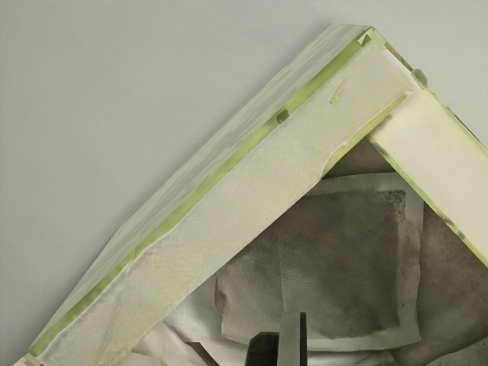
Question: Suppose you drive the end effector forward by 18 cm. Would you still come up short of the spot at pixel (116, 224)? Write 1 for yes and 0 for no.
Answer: 0

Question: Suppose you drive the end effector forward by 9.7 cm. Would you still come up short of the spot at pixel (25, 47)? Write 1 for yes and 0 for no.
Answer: 1

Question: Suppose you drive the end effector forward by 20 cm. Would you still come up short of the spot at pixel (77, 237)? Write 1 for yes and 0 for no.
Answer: 0

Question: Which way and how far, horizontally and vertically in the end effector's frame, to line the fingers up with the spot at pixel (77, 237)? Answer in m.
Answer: left: 0.133 m / down: 0.012 m

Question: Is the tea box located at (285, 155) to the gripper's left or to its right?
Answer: left

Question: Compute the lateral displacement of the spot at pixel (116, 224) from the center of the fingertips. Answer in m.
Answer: left: 0.115 m

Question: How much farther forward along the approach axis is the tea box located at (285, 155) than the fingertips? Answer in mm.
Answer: approx. 6 mm

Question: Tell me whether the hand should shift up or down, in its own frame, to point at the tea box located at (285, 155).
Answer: up

